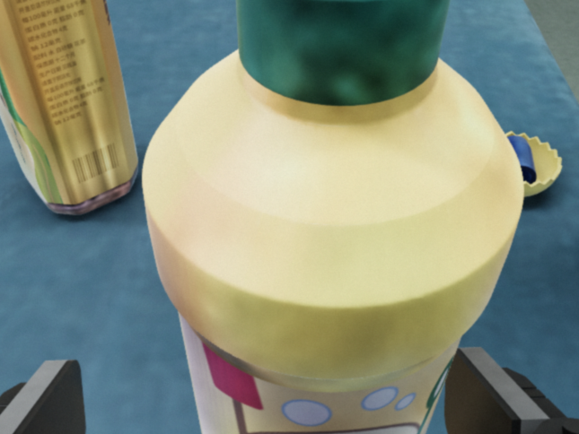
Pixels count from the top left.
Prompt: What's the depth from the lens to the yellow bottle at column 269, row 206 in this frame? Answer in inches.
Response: Roughly 3.2 inches from the viewpoint.

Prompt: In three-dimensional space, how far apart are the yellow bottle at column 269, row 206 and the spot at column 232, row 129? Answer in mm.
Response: Around 12 millimetres.

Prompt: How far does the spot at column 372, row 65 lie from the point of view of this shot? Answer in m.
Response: It's 0.076 metres away.

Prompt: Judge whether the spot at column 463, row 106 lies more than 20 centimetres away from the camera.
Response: Nope

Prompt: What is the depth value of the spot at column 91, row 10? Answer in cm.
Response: 28.4 centimetres, roughly.

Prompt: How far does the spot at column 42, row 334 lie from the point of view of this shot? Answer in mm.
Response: Approximately 293 millimetres.

